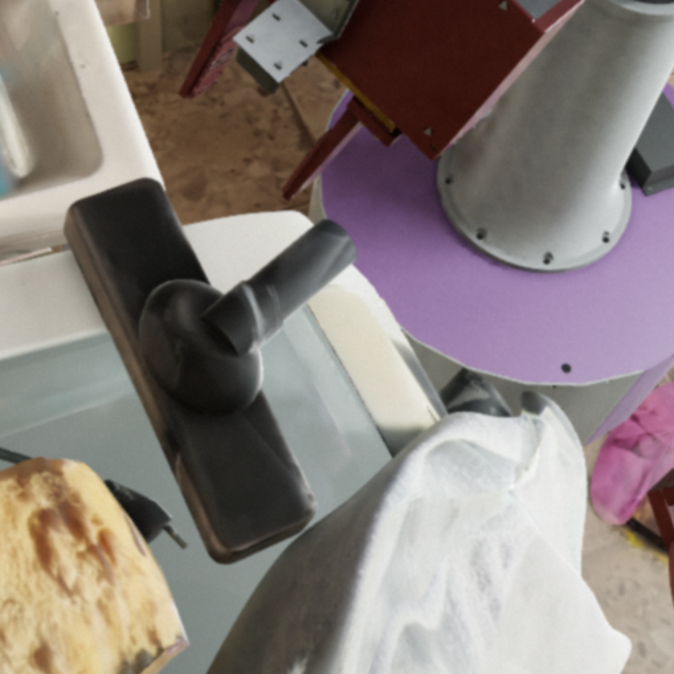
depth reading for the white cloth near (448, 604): 68.1 centimeters
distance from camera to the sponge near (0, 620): 57.6 centimeters
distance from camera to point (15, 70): 90.9 centimeters
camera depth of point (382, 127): 52.2 centimeters
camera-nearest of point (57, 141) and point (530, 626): point (530, 626)
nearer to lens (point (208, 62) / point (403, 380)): point (208, 62)
